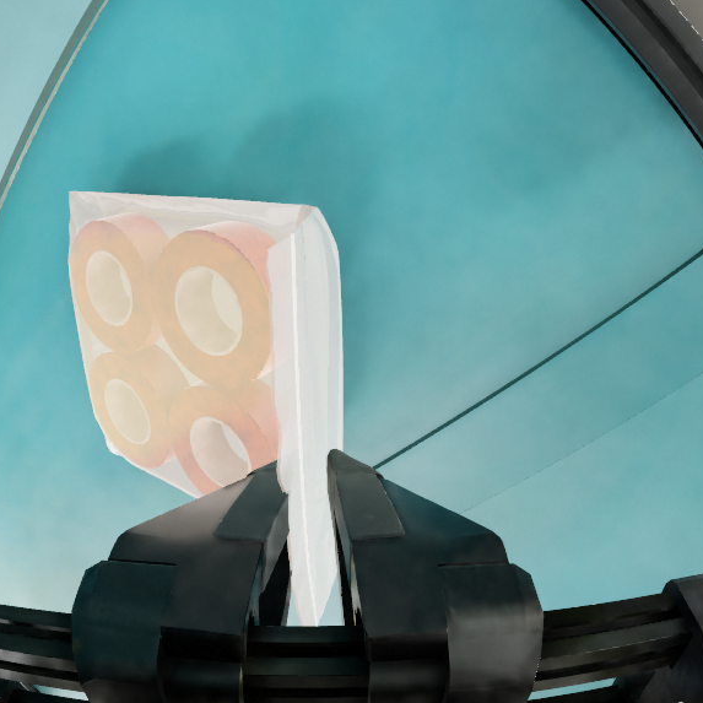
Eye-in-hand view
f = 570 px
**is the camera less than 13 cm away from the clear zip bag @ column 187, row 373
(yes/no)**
No.

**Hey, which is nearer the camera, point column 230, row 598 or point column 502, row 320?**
Point column 230, row 598.

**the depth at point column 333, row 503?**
14.3 cm.

